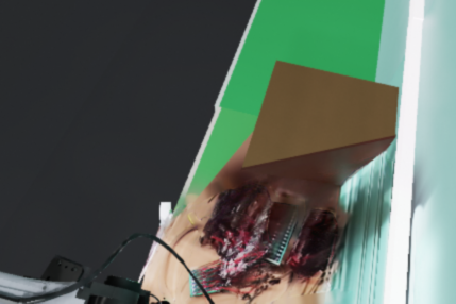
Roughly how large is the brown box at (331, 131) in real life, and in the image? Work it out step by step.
Real size ≈ 26.2 cm
Endpoints: (258, 115), (390, 144)
Size in pixels = √((390 − 258)² + (144 − 115)²) = 135 px
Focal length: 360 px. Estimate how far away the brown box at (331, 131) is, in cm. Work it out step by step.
Distance from the camera = focal length × real size ÷ size in pixels = 360 × 26.2 ÷ 135 = 69.9 cm
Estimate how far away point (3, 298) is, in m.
0.356
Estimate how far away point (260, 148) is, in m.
0.653
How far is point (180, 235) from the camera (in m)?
0.783
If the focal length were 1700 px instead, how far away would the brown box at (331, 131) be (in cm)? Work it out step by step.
Distance from the camera = focal length × real size ÷ size in pixels = 1700 × 26.2 ÷ 135 = 329.9 cm
